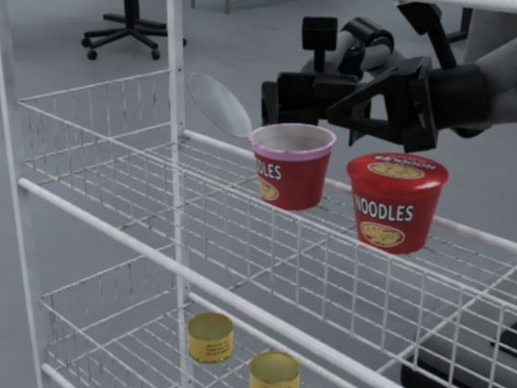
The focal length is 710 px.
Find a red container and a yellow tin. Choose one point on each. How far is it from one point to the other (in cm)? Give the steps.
Red container: at (389, 215), depth ≈ 65.6 cm
Yellow tin: at (266, 375), depth ≈ 87.5 cm
Gap across the image ≈ 22.9 cm
Depth gap = 87.5 - 65.6 = 21.9 cm
Distance = √(gap across the image² + depth gap²) = √(22.9² + 21.9²) = 31.7 cm
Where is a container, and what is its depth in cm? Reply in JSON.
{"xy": [285, 167], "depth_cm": 74.3}
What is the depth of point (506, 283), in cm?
138.1
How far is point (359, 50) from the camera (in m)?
0.968
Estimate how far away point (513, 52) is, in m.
0.630
